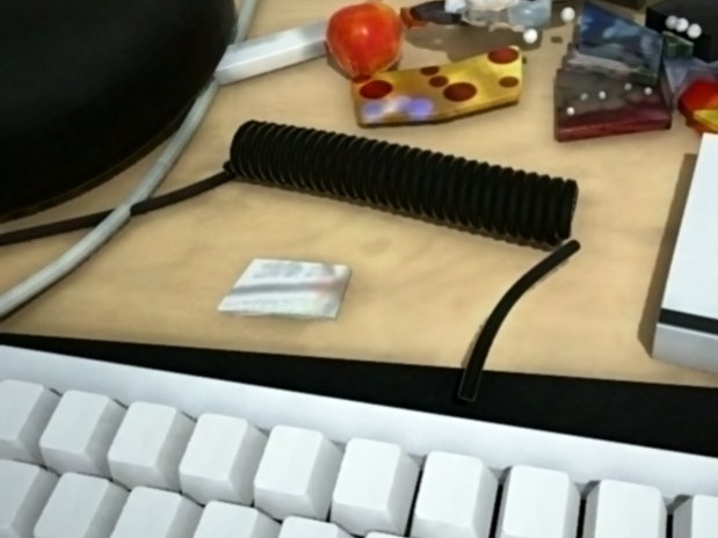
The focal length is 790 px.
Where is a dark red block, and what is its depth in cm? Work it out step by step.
Position in the image: (606, 87)
Edge pixels: (556, 92), (661, 90)
Apparent size = √((661 − 556)² + (92 − 90)²) = 105 px
Physical size ≈ 4.4 cm
Distance from the camera = focal length × physical size / apparent size = 790 × 4.4 / 105 = 33.1 cm
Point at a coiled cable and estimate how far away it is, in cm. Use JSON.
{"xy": [514, 210], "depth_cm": 27.2}
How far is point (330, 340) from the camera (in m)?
0.260
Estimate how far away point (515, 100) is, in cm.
34.1
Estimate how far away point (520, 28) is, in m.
0.356
